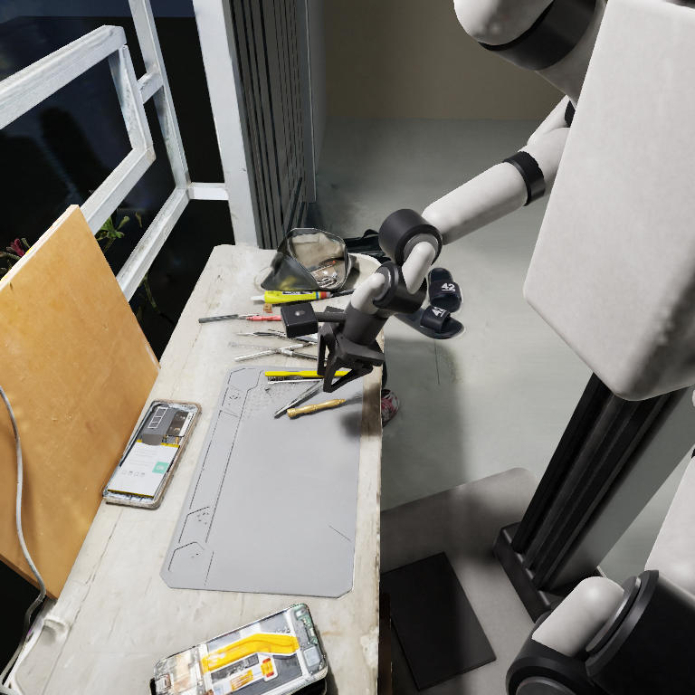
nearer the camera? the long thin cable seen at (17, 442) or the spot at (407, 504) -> The long thin cable seen at (17, 442)
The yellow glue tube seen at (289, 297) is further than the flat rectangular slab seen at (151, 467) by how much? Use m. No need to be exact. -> Roughly 0.27 meters
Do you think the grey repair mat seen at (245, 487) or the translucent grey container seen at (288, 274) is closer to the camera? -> The grey repair mat
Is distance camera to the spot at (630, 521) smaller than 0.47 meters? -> No
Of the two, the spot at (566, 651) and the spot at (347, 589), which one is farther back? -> The spot at (347, 589)
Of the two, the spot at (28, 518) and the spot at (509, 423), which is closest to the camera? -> The spot at (28, 518)
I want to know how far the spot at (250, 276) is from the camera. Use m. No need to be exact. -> Roughly 1.06 meters
